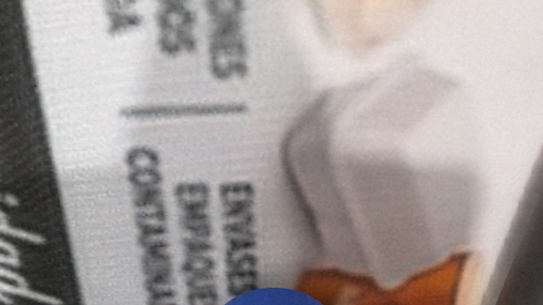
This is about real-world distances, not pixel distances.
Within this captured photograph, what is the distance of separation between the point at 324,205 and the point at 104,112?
0.169 feet

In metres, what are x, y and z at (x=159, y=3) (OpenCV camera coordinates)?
(-0.021, -0.029, 0.090)

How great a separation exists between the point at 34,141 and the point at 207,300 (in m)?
0.054

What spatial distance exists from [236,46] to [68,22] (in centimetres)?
3.3

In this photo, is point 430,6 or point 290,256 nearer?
point 430,6

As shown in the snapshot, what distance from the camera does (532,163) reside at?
0.101 m

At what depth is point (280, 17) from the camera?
0.091 meters

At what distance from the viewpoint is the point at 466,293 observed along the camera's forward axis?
0.114m

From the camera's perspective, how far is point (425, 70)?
94 mm

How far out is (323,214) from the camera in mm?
106

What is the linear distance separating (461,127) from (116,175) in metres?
0.074

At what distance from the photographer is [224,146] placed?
101mm

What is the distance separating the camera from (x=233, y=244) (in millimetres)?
109

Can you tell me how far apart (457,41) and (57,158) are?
86 mm

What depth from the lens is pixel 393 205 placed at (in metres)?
0.105

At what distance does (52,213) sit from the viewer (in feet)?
0.346

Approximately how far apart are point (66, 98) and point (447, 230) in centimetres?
8.8

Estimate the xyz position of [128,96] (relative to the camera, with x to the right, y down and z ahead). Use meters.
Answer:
(-0.029, -0.012, 0.097)

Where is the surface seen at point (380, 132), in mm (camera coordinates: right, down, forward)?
(23, -4, 99)

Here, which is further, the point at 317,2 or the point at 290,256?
the point at 290,256
